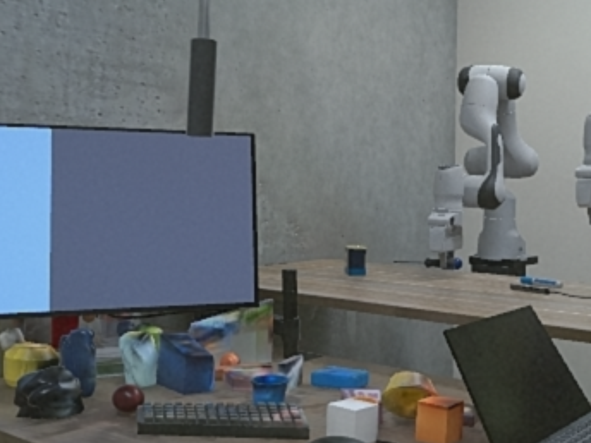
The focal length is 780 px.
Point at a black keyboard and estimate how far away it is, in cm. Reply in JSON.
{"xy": [237, 426], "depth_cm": 120.8}
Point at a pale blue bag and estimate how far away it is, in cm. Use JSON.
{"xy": [138, 373], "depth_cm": 147.5}
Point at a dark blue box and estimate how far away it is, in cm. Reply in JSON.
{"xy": [184, 376], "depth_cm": 144.1}
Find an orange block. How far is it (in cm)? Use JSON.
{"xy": [432, 423], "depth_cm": 120.5}
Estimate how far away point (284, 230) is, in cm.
255.2
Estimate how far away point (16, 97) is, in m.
1.807
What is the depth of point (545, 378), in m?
1.277
